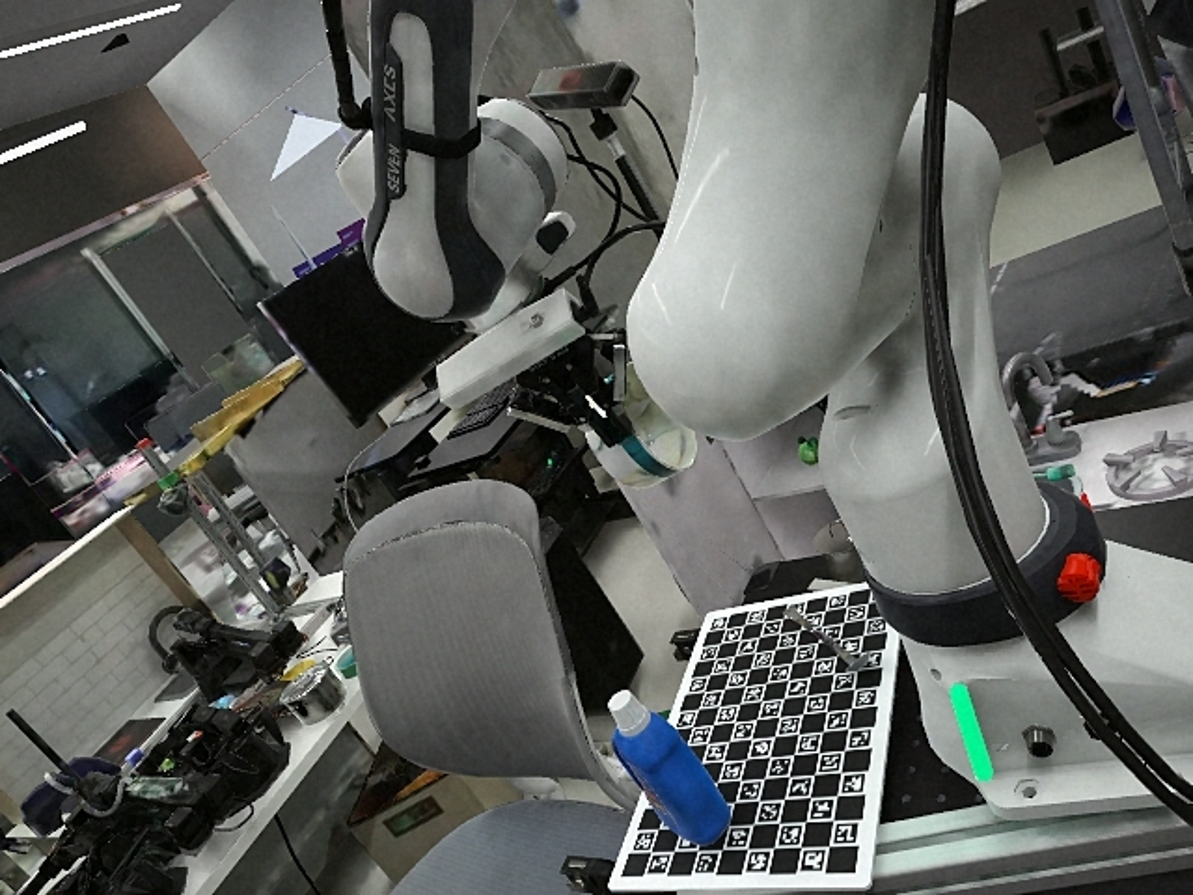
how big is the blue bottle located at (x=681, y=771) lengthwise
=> 3.9 inches
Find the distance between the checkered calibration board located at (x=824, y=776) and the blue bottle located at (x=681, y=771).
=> 4.2 inches
